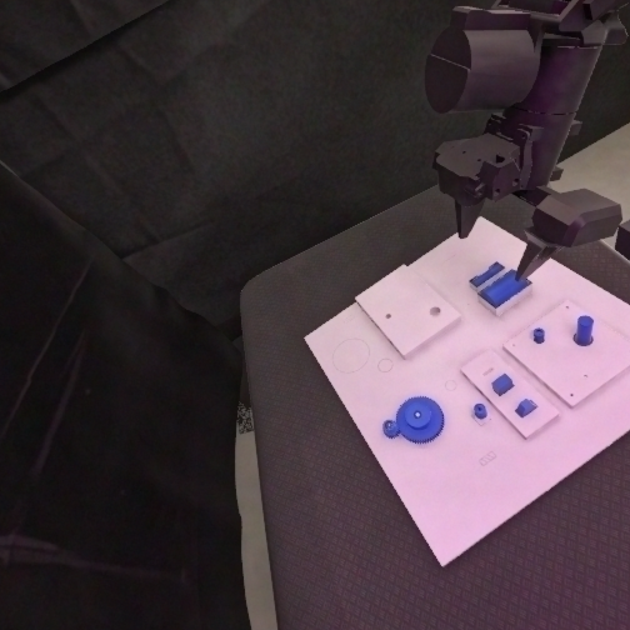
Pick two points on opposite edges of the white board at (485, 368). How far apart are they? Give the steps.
Actual size ≈ 38.3 cm
Opposite edges: (372, 451), (598, 286)
Apparent size = sqrt((598 - 372)^2 + (451 - 286)^2) = 280 px
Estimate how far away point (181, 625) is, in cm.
89.8
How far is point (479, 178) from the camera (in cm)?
32.7
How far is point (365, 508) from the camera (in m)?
0.496
